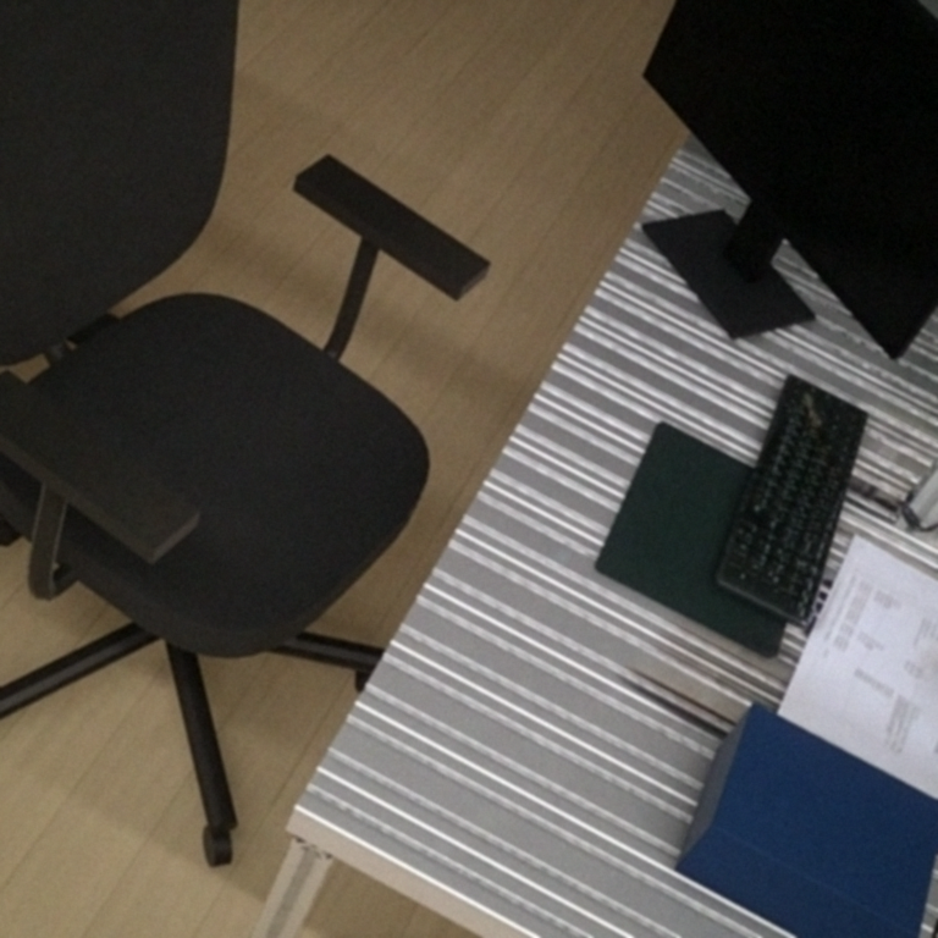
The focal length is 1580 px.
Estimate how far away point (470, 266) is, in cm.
197.9
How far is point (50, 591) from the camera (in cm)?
177.7
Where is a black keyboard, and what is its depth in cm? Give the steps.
Location: (784, 502)
Edges: (748, 484), (840, 516)
Apparent span = sqrt((840 - 748)**2 + (516 - 484)**2) = 97 px
True span ~ 11.0 cm
Depth = focal length * true span / apparent span = 1580 * 11.0 / 97 = 179.2 cm
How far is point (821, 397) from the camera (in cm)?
189.8
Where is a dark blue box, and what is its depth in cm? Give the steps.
Location: (858, 872)
Edges: (704, 781), (927, 899)
Apparent span = sqrt((927 - 704)**2 + (899 - 781)**2) = 252 px
True span ~ 21.6 cm
Depth = focal length * true span / apparent span = 1580 * 21.6 / 252 = 135.4 cm
